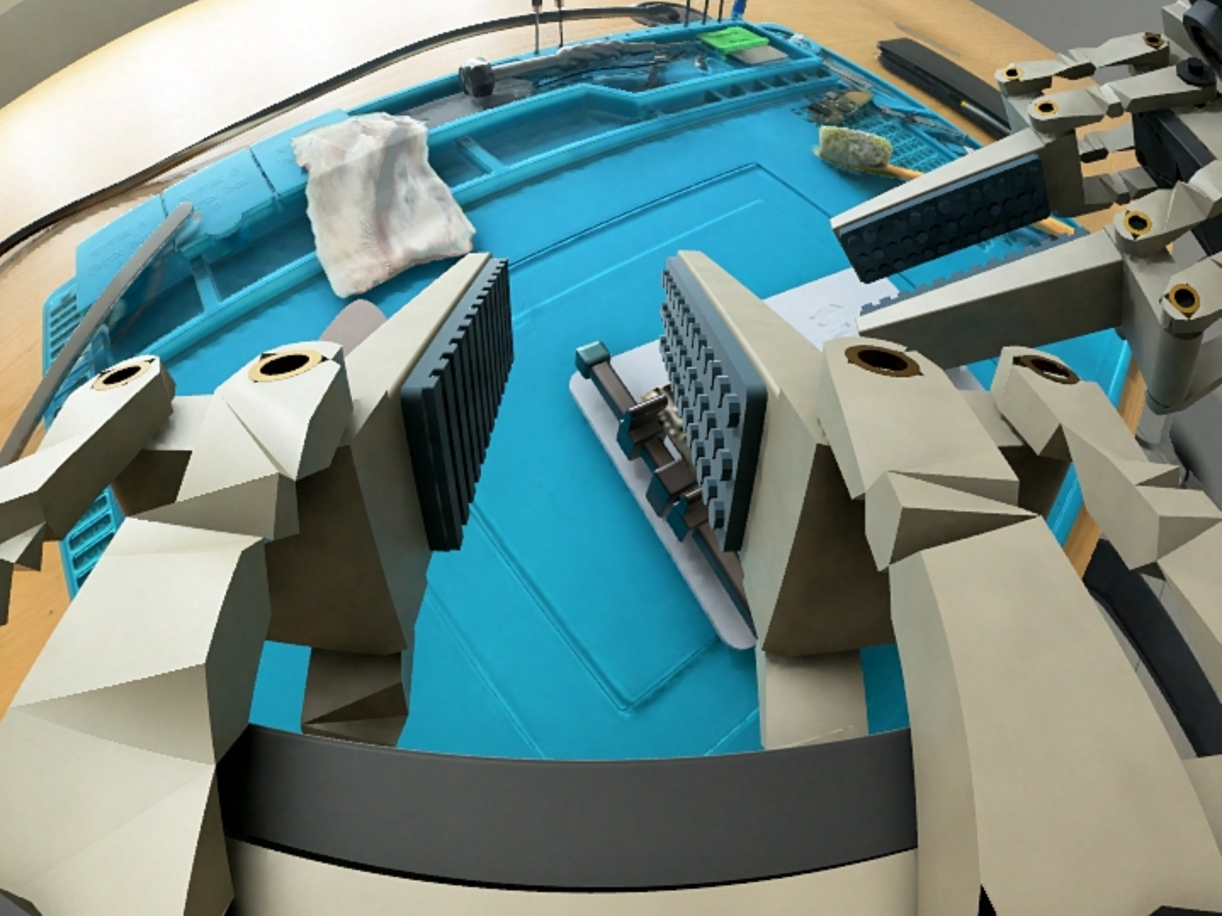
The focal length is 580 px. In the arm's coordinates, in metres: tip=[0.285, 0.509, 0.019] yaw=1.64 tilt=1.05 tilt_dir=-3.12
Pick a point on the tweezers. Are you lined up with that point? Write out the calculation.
Tweezers: pixel (29, 424)
Spot straight below the gripper: (572, 448)
Error right in the picture ≈ -0.174 m
Error up in the picture ≈ -0.005 m (measured in the arm's xy plane; from this camera angle, the point appears above the landing spot)
Picture right, in the arm's axes = (cos(yaw), sin(yaw)) = (cos(1.64), sin(1.64)) = (-0.069, 0.998)
Picture up, in the arm's axes = (-sin(yaw), cos(yaw)) = (-0.998, -0.069)
Move = error right * picture right + error up * picture up = -0.174 * (-0.069, 0.998) + (-0.005) * (-0.998, -0.069) = (0.017, -0.173) m
Target = tip + move = (0.285, 0.509) + (0.017, -0.173) = (0.302, 0.336) m
Distance to move = sqrt(0.017^2 + (-0.173)^2) = 0.174 m
Lined up (within 0.02 m)? 0.174 >= 0.02, so no
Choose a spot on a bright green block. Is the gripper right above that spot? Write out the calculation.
Bright green block: pixel (729, 39)
Spot straight below the gripper: (572, 448)
Error right in the picture ≈ 0.089 m
Error up in the picture ≈ 0.265 m
Picture right, in the arm's axes = (cos(yaw), sin(yaw)) = (cos(1.64), sin(1.64)) = (-0.069, 0.998)
Picture up, in the arm's axes = (-sin(yaw), cos(yaw)) = (-0.998, -0.069)
Move = error right * picture right + error up * picture up = 0.089 * (-0.069, 0.998) + 0.265 * (-0.998, -0.069) = (-0.271, 0.071) m
Target = tip + move = (0.285, 0.509) + (-0.271, 0.071) = (0.014, 0.580) m
Distance to move = sqrt((-0.271)^2 + 0.071^2) = 0.280 m
Lined up (within 0.02 m)? 0.280 >= 0.02, so no
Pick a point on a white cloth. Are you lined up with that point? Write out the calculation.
White cloth: pixel (417, 221)
Spot straight below the gripper: (572, 448)
Error right in the picture ≈ -0.052 m
Error up in the picture ≈ 0.078 m
Picture right, in the arm's axes = (cos(yaw), sin(yaw)) = (cos(1.64), sin(1.64)) = (-0.069, 0.998)
Picture up, in the arm's axes = (-sin(yaw), cos(yaw)) = (-0.998, -0.069)
Move = error right * picture right + error up * picture up = -0.052 * (-0.069, 0.998) + 0.078 * (-0.998, -0.069) = (-0.074, -0.057) m
Target = tip + move = (0.285, 0.509) + (-0.074, -0.057) = (0.211, 0.452) m
Distance to move = sqrt((-0.074)^2 + (-0.057)^2) = 0.093 m
Lined up (within 0.02 m)? 0.093 >= 0.02, so no
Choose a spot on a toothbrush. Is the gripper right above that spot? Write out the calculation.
Toothbrush: pixel (840, 143)
Spot straight below the gripper: (572, 448)
Error right in the picture ≈ 0.113 m
Error up in the picture ≈ 0.143 m
Picture right, in the arm's axes = (cos(yaw), sin(yaw)) = (cos(1.64), sin(1.64)) = (-0.069, 0.998)
Picture up, in the arm's axes = (-sin(yaw), cos(yaw)) = (-0.998, -0.069)
Move = error right * picture right + error up * picture up = 0.113 * (-0.069, 0.998) + 0.143 * (-0.998, -0.069) = (-0.151, 0.103) m
Target = tip + move = (0.285, 0.509) + (-0.151, 0.103) = (0.134, 0.612) m
Distance to move = sqrt((-0.151)^2 + 0.103^2) = 0.183 m
Lined up (within 0.02 m)? 0.183 >= 0.02, so no
